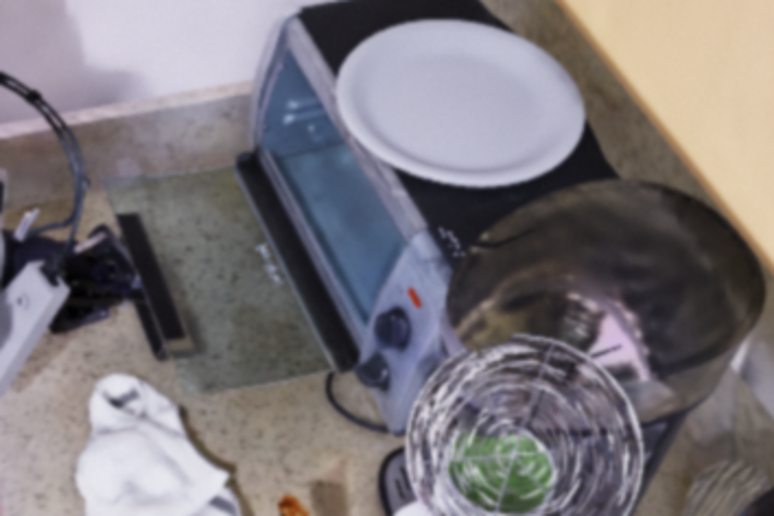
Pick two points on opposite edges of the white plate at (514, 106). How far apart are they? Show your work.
Actual size: about 22.0 cm
Edges: (337, 102), (583, 102)
Apparent size = 583 - 337 = 246 px
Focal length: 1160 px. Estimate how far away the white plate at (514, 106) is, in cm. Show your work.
Depth = focal length * actual size / apparent size = 1160 * 22.0 / 246 = 103.7 cm
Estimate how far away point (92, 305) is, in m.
1.082
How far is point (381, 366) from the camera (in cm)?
100.3
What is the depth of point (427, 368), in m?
0.958
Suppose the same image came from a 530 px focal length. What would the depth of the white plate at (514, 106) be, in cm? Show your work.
Depth = focal length * actual size / apparent size = 530 * 22.0 / 246 = 47.4 cm
